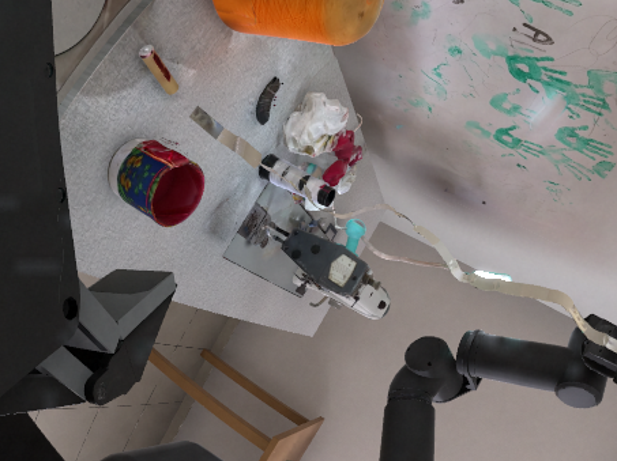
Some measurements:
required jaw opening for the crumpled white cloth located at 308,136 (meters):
0.087
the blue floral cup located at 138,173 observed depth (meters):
0.410
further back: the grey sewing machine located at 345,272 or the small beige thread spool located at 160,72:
grey sewing machine
